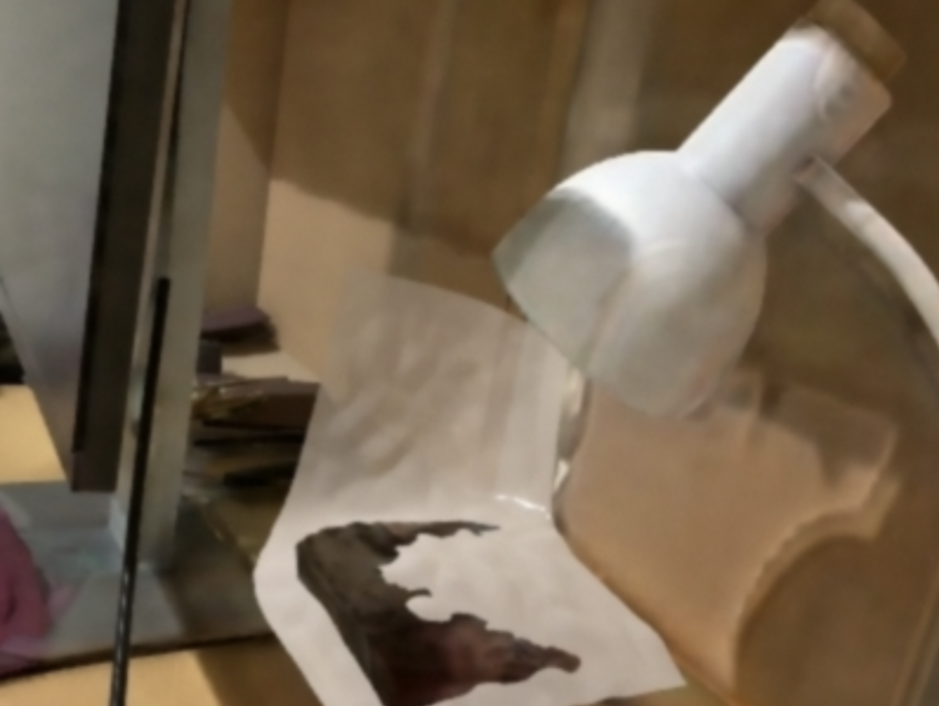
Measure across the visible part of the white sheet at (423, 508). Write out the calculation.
Real size ≈ 23.8 cm
Edges: (254, 570), (554, 461)
Size in the image = sqrt((554 - 254)^2 + (570 - 461)^2) = 319 px
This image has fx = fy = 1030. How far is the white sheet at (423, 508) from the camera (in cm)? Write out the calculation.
Distance from the camera = focal length * real size / size in the image = 1030 * 23.8 / 319 = 76.8 cm
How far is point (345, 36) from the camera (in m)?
1.069
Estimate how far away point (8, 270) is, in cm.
59.2
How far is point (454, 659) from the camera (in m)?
0.567
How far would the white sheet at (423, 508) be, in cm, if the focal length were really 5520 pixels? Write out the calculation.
Distance from the camera = focal length * real size / size in the image = 5520 * 23.8 / 319 = 411.8 cm
